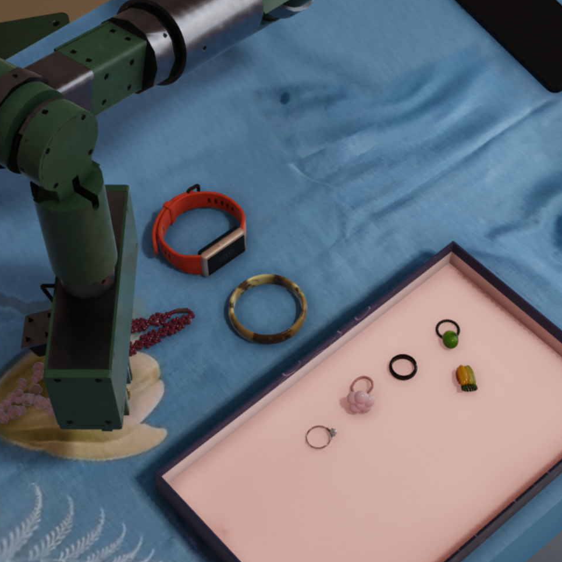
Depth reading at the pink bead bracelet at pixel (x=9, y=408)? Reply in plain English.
Estimated at 96.2 cm.
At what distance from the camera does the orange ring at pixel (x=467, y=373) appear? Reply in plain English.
Roughly 96.8 cm from the viewpoint.
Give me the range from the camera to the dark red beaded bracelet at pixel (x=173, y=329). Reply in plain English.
Its depth is about 100.2 cm.
